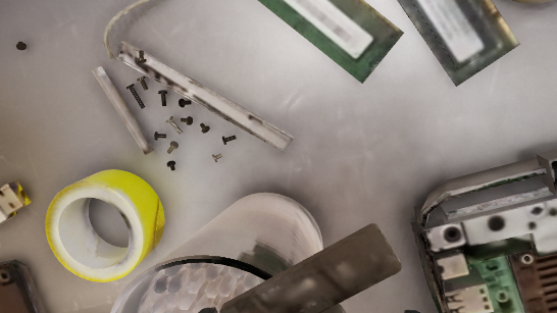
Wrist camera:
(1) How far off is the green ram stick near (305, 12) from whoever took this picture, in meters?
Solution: 0.171 metres
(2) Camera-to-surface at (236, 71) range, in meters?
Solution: 0.185 metres
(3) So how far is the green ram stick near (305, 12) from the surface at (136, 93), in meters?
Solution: 0.087 metres
